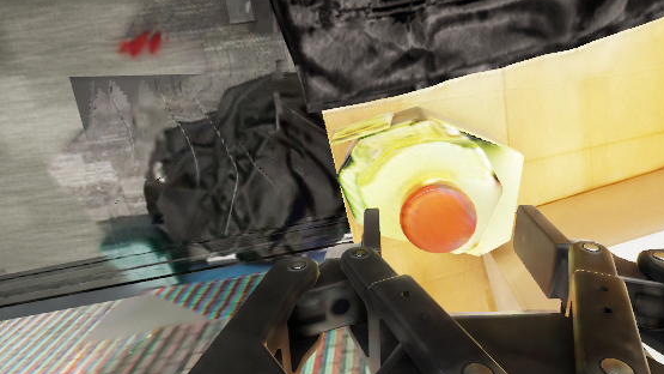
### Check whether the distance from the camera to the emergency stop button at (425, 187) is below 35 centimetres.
Yes

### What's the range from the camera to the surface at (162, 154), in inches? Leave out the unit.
50.0

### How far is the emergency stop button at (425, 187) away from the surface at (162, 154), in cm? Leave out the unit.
121.8

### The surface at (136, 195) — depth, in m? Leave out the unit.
1.342

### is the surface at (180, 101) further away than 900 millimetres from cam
Yes

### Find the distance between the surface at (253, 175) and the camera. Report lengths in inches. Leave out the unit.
50.4

